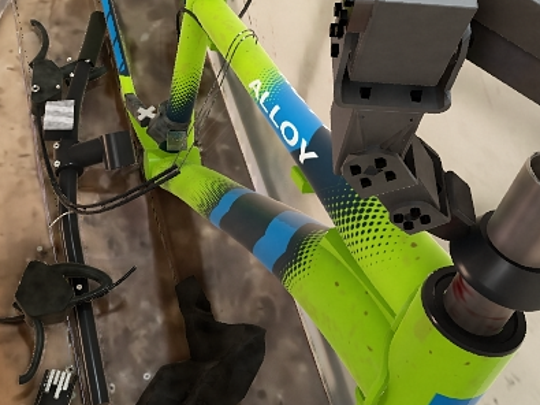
Distance of the black bicycle component located at (x=40, y=283) from the lens?
A) 0.78 m B) 1.25 m C) 2.02 m D) 0.48 m
A
Measured from the camera, is the black headset cover located at (x=528, y=288) farther than pixel (x=261, y=333)?
A) No B) Yes
A
How distant is the black headset cover located at (x=528, y=288) from the black bicycle component located at (x=40, y=283)?
A) 1.40 m B) 0.29 m C) 0.64 m
C
dist pixel (x=200, y=62) to pixel (x=293, y=236)?
A) 0.68 m B) 0.39 m
B
please estimate depth for pixel (x=394, y=359)
A) 0.54 m B) 0.19 m C) 0.32 m
C
distance from camera to pixel (x=148, y=148)?
A) 0.89 m B) 2.55 m C) 0.53 m D) 1.51 m
A
In terms of distance to the camera, which is greater: pixel (x=341, y=14) or pixel (x=200, y=62)?
A) pixel (x=200, y=62) B) pixel (x=341, y=14)
A
